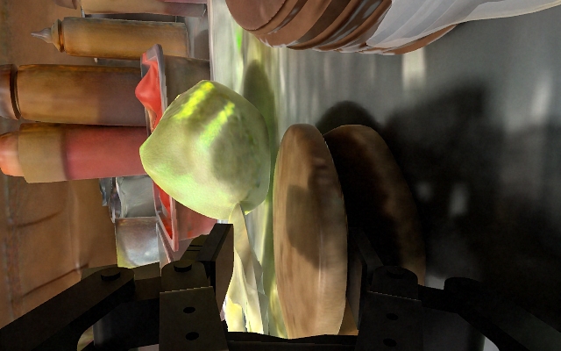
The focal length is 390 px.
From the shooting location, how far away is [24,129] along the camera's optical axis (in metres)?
0.485

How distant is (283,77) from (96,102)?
33.9 centimetres

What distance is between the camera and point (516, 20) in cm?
10.4

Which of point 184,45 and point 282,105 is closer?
point 282,105

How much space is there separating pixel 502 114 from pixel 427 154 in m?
0.031

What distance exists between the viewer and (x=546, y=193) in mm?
100

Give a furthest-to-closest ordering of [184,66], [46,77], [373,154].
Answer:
[46,77], [184,66], [373,154]

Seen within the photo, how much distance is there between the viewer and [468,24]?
0.387 ft

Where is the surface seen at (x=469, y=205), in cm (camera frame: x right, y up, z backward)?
(6.0, -1.0, -12.3)

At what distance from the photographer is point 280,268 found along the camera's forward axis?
189mm

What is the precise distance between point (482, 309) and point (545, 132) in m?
0.048

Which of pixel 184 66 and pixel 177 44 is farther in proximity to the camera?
pixel 177 44

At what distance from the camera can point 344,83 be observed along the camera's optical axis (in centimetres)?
18.1

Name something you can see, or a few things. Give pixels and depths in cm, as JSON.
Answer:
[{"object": "green lettuce", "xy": [227, 140], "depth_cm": 24.0}, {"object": "brown sauce squeeze bottle", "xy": [83, 84], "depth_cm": 48.1}, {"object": "mustard squeeze bottle", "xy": [109, 32], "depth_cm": 51.1}, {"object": "patty", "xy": [308, 238], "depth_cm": 14.0}, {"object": "red sauce squeeze bottle", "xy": [98, 158], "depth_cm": 50.8}]

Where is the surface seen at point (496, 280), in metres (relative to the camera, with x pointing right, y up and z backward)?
(0.065, -0.031, -0.116)

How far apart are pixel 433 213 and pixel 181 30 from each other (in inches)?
19.77

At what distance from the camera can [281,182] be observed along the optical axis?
18.4cm

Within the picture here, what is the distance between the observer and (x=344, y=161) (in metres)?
0.163
